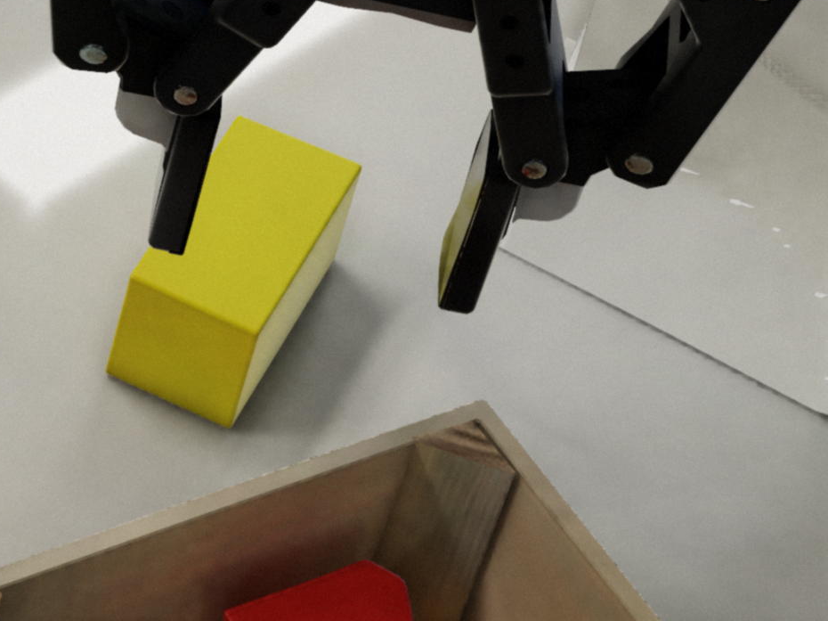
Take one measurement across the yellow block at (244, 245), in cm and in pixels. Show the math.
Real size ≈ 6.6 cm
Opposite edges: (154, 394), (307, 142)
Apparent size = √((307 - 154)² + (394 - 142)²) = 295 px
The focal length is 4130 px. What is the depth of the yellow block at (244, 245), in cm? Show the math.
Distance = focal length × real size / apparent size = 4130 × 6.6 / 295 = 92.4 cm
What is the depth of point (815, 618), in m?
0.86
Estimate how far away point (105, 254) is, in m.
0.89
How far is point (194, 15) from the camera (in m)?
0.77
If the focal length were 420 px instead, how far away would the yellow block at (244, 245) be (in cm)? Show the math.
Distance = focal length × real size / apparent size = 420 × 6.6 / 295 = 9.4 cm
